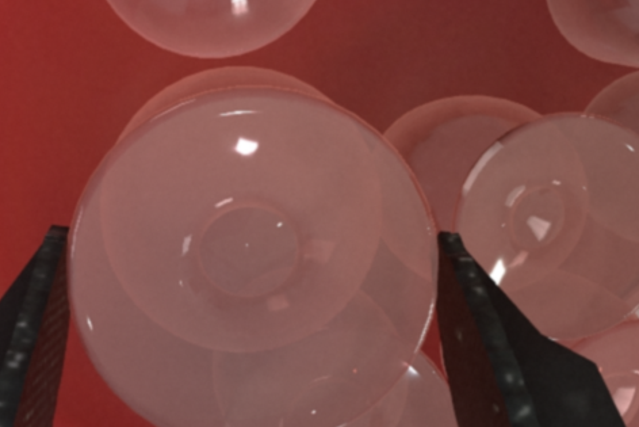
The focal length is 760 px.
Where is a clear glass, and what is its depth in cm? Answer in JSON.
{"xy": [232, 289], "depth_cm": 12.3}
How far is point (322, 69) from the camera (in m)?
0.272
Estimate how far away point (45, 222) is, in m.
0.273
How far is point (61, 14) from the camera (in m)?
0.264
